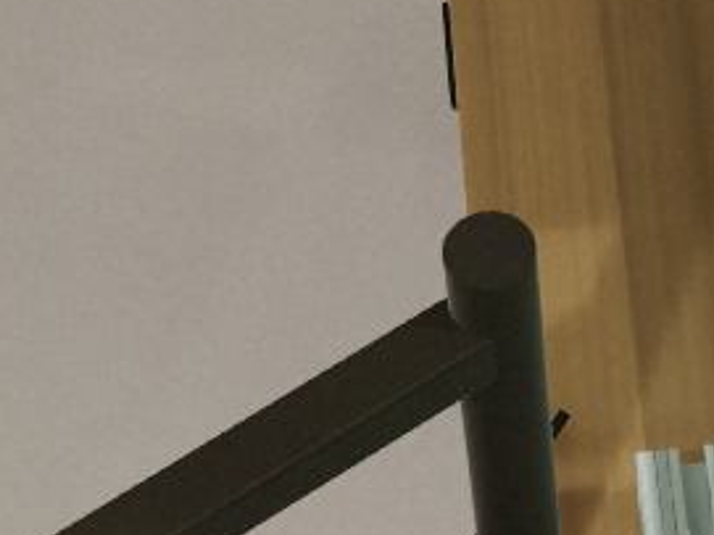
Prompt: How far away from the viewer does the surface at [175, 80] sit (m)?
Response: 2.44

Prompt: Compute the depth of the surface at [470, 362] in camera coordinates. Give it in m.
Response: 1.16

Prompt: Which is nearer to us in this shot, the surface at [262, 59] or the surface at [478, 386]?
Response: surface at [478, 386]

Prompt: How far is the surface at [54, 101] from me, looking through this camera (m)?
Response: 2.44

